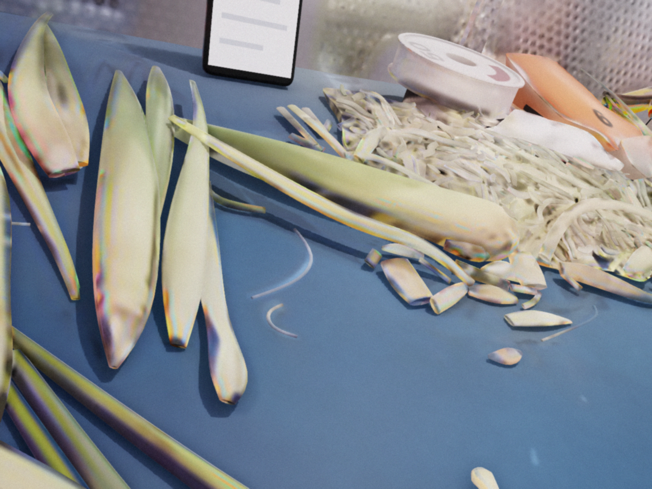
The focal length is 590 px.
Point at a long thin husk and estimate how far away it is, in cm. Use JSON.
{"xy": [289, 190], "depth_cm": 29.9}
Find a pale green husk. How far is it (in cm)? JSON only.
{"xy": [144, 167], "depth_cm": 27.3}
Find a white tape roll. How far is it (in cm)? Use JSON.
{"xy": [429, 58], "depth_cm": 45.6}
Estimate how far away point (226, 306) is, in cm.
23.1
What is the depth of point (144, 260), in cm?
22.3
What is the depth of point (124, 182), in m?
0.255
